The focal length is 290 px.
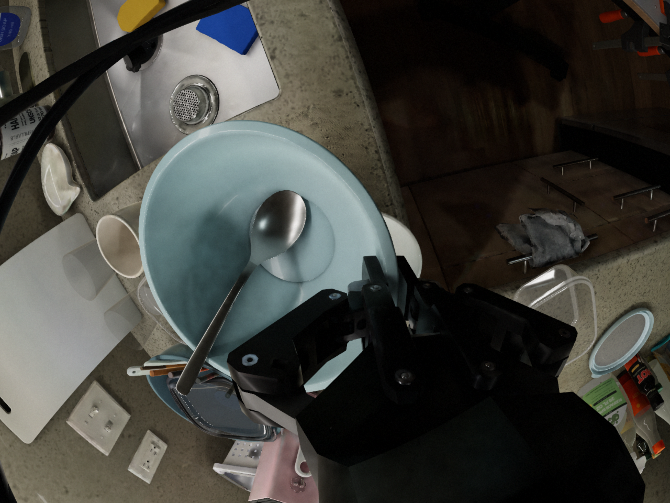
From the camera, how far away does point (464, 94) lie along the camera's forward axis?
960mm

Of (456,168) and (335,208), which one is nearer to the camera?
(335,208)

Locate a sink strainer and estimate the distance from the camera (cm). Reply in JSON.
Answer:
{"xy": [200, 105], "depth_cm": 42.2}

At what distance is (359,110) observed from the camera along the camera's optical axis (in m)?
0.291

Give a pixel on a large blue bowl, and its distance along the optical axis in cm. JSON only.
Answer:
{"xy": [159, 386], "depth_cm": 45.4}

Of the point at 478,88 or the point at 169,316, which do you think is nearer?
the point at 169,316

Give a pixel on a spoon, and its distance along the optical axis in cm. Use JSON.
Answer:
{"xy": [267, 237], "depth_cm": 23.2}

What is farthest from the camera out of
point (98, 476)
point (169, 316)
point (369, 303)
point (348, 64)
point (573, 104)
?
point (573, 104)

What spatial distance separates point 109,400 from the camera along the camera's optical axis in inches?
16.68

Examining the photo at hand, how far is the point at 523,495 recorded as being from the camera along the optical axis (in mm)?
24

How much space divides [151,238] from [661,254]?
74.6cm

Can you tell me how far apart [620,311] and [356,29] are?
1191 mm

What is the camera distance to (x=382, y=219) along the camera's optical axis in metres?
0.137

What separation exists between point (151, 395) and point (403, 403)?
2.349 ft

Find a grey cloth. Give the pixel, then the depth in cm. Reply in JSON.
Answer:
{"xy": [557, 241], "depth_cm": 40.9}

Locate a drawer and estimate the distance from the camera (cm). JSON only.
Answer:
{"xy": [554, 173], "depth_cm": 75.1}

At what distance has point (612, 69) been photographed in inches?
28.55

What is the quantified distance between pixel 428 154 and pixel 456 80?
0.330 m

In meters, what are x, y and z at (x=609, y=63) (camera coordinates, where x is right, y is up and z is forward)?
(1.263, 0.865, 0.718)

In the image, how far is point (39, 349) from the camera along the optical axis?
29.1 cm

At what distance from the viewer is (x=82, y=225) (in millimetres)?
401

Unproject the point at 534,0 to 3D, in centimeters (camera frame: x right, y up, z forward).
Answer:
(82.4, 103.4, 68.7)
